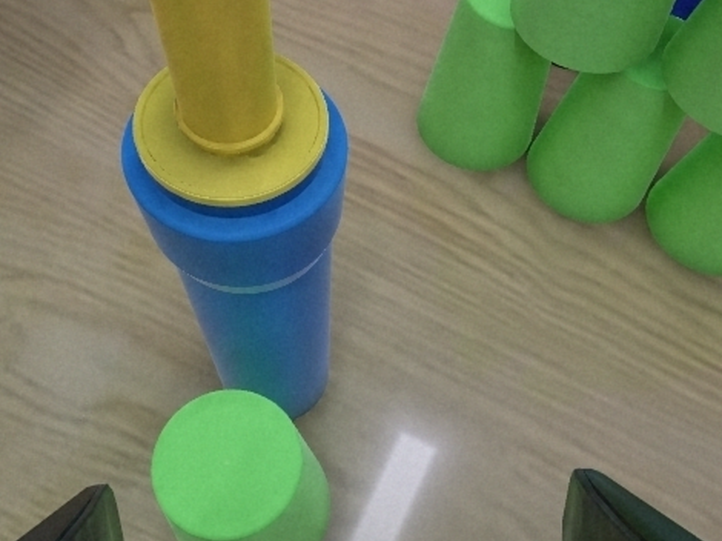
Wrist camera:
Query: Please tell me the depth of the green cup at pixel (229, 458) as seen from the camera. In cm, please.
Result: 19.5 centimeters
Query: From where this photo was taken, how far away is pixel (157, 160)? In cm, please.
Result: 14.5 centimeters
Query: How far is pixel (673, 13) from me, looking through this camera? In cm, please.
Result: 34.7 centimeters
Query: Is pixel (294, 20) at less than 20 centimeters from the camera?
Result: no
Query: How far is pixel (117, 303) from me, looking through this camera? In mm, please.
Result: 305 millimeters
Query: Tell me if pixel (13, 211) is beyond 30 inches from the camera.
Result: no
